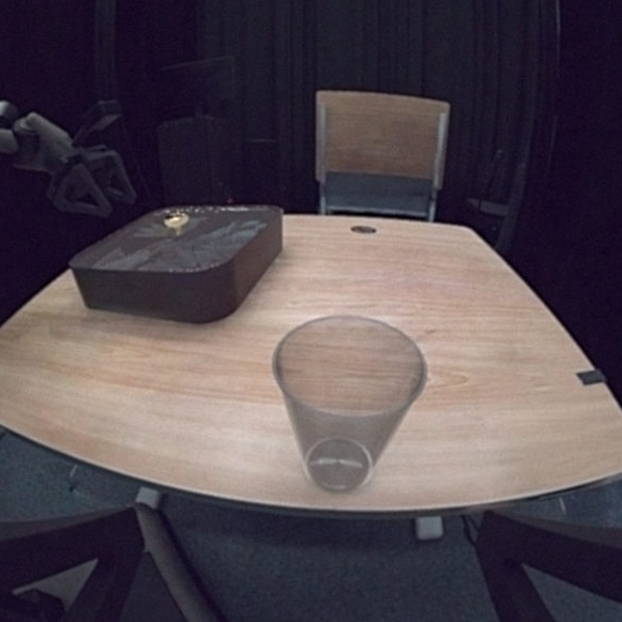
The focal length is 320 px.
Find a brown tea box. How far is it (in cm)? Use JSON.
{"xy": [201, 294], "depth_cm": 30.5}
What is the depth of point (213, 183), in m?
1.699
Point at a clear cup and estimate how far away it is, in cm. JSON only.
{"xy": [358, 378], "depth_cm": 18.9}
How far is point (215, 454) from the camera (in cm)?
20.0
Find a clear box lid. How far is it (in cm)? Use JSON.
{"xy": [171, 248], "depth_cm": 35.7}
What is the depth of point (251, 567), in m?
0.582
